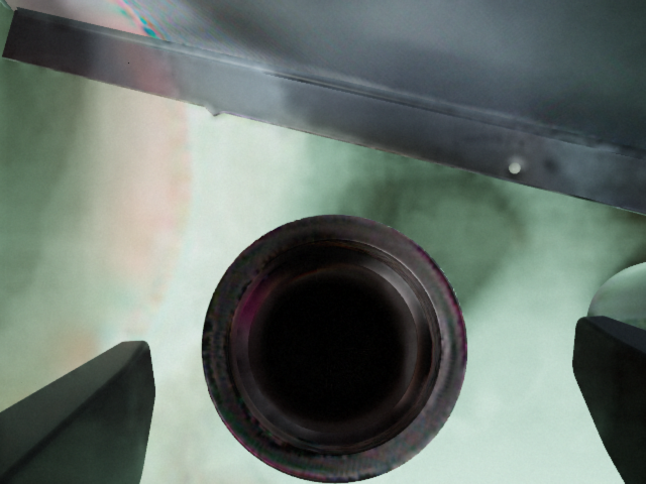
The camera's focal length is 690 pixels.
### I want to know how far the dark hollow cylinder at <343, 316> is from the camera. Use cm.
Around 21.3 centimetres.

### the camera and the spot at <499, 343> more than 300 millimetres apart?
No.

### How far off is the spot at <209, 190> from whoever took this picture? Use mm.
Around 235 millimetres.

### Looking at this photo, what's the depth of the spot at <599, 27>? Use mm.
Around 172 millimetres.

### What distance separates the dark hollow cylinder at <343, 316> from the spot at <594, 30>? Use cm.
Around 10.5 centimetres.

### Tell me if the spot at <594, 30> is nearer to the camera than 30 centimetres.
Yes.

